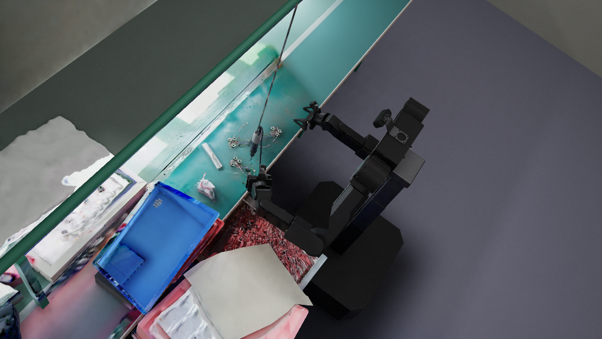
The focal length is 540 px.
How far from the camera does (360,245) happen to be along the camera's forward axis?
9.996ft

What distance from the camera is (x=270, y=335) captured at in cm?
201.1

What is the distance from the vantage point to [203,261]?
2092mm

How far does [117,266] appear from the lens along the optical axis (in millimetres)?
2046

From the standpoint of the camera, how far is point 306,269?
2.418 metres

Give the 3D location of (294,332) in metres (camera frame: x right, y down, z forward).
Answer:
(-0.026, 0.617, 2.044)

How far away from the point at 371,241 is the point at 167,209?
4.368 ft

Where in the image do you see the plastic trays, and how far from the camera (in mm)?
[148,328], 1901 mm

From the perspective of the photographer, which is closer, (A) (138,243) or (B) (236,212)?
(A) (138,243)

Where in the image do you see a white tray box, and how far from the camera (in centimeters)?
(97,231), 209.9 centimeters

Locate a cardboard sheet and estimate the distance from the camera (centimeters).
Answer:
[245, 306], 203.7 centimeters

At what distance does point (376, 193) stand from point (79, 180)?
1281 millimetres

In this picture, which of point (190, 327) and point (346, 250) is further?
point (346, 250)

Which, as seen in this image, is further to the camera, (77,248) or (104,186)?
(104,186)

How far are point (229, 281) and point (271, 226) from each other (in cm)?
44.1

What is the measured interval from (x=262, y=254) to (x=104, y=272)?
2.084ft

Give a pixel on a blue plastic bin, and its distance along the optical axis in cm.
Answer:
(136, 268), 205.6 cm

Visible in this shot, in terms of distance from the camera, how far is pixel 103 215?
2.137 m

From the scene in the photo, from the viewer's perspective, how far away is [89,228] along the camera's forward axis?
2105mm

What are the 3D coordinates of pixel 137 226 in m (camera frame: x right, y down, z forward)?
(-0.644, 0.224, 2.125)

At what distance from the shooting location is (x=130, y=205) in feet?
7.375
